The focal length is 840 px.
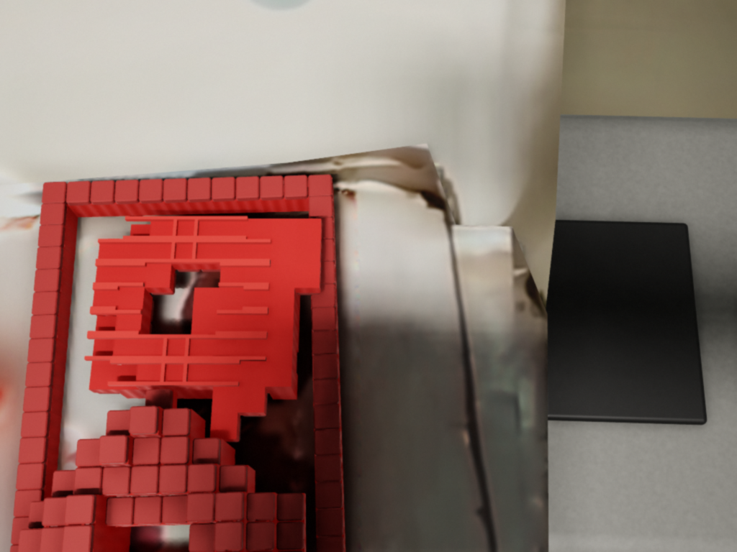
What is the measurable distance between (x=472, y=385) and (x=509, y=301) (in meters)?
0.03

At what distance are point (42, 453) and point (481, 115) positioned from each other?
0.559 feet

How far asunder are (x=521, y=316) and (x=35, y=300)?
14.3cm

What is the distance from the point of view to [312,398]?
9.64 inches

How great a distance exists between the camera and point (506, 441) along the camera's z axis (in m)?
0.24

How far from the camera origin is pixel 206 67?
0.944ft

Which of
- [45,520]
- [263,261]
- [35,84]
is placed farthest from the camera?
[35,84]

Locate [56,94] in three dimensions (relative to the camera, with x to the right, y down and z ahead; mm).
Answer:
(-106, -62, 285)

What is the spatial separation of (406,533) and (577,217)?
65.2 centimetres

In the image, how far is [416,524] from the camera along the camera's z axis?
234 mm

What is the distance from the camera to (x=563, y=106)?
1.10 metres

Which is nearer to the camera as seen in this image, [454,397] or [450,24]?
[454,397]

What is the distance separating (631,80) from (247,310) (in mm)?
994

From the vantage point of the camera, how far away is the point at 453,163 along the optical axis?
0.28m

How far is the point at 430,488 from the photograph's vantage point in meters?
0.24

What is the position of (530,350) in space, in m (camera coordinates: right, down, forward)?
(0.048, 0.022, 0.251)

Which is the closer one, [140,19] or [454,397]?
[454,397]

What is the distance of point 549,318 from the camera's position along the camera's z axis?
79.9 cm

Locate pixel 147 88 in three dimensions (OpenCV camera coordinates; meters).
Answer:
(-0.075, -0.064, 0.285)

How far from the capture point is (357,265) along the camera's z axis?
0.26 m

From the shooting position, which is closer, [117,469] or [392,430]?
[117,469]

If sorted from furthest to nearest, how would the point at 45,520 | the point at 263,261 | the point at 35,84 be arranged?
the point at 35,84 > the point at 263,261 > the point at 45,520

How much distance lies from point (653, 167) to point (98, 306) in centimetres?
73.4
